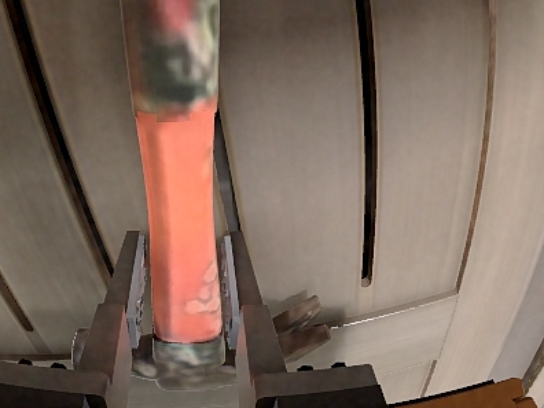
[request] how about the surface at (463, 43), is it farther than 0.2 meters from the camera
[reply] nope
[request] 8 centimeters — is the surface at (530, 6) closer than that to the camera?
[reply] nope
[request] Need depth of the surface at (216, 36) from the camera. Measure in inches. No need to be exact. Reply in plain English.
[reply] The distance from the camera to the surface at (216, 36) is 4 inches.
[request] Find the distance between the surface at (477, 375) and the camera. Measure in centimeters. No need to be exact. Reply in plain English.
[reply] The range from the camera to the surface at (477, 375) is 28 centimeters.
